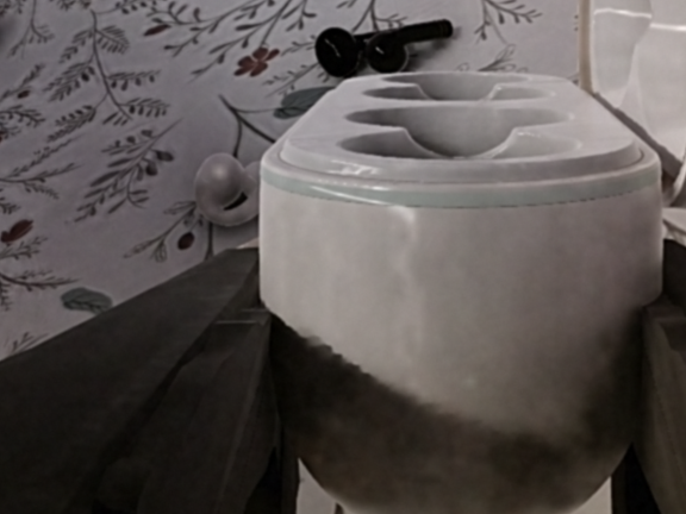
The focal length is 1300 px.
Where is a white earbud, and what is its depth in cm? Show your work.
Position in the image: (211, 185)
Opposite edges: (227, 153), (227, 225)
Span in pixels = 225 - 153 = 72 px
True span ≈ 2.3 cm
Depth = focal length · true span / span in pixels = 1300 · 2.3 / 72 = 41.5 cm
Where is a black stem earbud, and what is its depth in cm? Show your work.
Position in the image: (388, 61)
Opposite edges: (369, 65), (435, 20)
Span in pixels = √((435 - 369)² + (65 - 20)²) = 80 px
True span ≈ 2.8 cm
Depth = focal length · true span / span in pixels = 1300 · 2.8 / 80 = 45.5 cm
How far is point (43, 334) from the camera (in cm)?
38.9
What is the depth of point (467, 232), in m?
0.07
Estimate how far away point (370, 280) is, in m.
0.07
